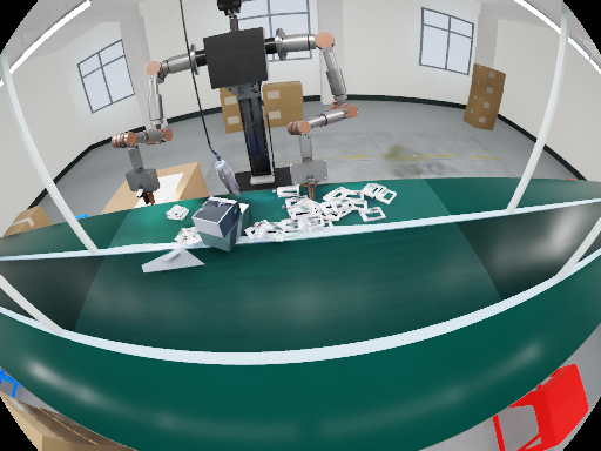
Which has the lower depth value, pixel 364,410 or pixel 101,328?
(A) pixel 101,328
(B) pixel 364,410
(B)
Compute the depth of pixel 285,448 in camera coordinates.
(A) 37.0 cm
(B) 17.7 cm
(A)
Taking 200 cm as the threshold, is the gray screw feeder at 228,224 beyond it from the camera?
(A) Yes
(B) No
(B)
Does the camera see pixel 308,243 at a greater distance than pixel 295,398?
(A) No
(B) Yes
(B)
